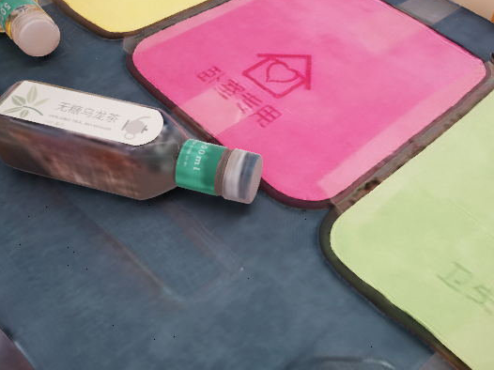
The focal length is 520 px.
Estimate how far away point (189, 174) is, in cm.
38.3
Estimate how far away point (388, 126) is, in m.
0.478
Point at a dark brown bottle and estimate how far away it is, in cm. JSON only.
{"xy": [50, 118], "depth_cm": 38.4}
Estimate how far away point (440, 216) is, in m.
0.413
